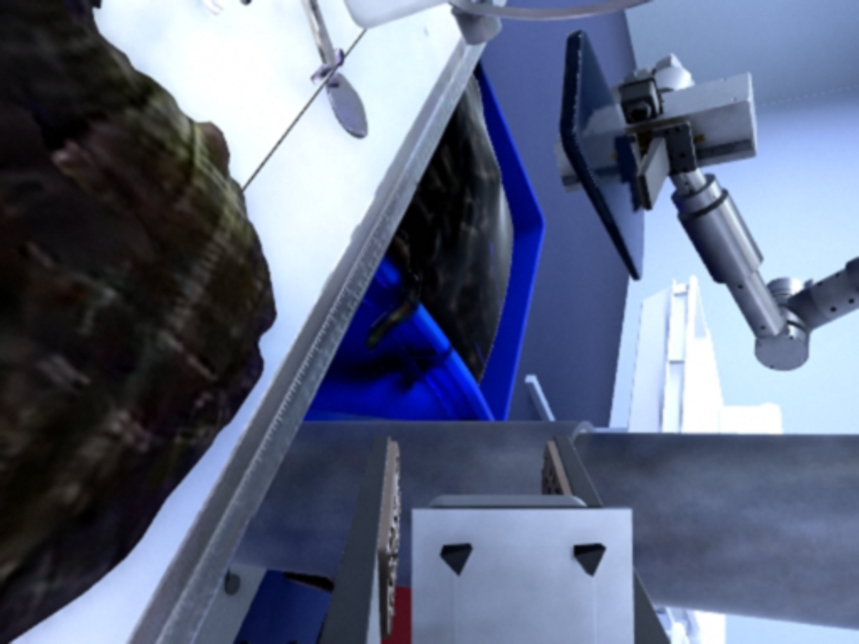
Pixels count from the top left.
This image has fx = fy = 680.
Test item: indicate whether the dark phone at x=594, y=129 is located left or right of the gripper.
right
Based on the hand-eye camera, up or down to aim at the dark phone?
up
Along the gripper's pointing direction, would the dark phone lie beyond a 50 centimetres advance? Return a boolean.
false
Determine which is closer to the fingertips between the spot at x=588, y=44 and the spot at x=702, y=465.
spot at x=588, y=44
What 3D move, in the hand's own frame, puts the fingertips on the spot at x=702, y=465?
19.0 centimetres right, 16.8 centimetres down, 27.2 centimetres forward
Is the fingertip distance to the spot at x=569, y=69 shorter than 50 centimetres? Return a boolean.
true
